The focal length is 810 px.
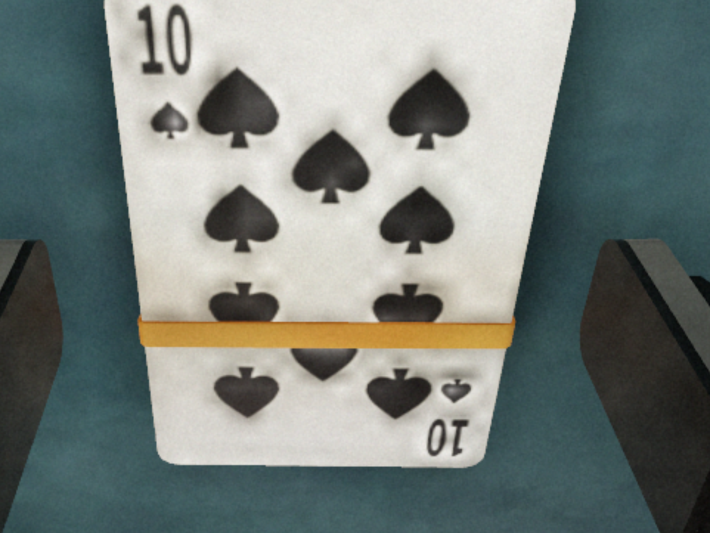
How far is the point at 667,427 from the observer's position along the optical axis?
10.0 cm

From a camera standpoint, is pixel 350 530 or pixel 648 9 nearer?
pixel 648 9

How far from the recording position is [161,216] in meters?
0.114

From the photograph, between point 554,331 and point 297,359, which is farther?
point 554,331

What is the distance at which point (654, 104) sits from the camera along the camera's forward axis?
5.03 inches

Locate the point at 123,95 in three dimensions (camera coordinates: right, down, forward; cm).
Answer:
(-3.0, -2.2, 10.2)

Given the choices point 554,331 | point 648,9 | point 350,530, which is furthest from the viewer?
point 350,530

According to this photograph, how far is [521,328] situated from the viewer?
0.502 feet

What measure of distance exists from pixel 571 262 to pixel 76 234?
0.280 ft

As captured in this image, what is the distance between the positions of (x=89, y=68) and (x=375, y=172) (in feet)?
0.151

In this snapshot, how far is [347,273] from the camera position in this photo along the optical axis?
12.2 cm

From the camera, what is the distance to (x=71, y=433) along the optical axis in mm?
163

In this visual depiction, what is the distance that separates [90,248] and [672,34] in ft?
0.321

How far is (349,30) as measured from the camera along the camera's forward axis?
3.92 inches

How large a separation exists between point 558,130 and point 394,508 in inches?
3.67

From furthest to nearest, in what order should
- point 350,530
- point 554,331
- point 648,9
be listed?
point 350,530 → point 554,331 → point 648,9

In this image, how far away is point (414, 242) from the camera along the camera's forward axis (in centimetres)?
11.9

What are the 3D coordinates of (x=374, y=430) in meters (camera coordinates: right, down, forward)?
(0.003, 0.028, 0.141)

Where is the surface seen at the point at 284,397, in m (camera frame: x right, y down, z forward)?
(-0.012, 0.022, 0.136)

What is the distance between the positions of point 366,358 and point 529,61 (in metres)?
0.053

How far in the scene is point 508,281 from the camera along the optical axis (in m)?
0.124

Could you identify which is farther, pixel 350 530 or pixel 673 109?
pixel 350 530

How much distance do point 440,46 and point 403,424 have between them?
0.067m
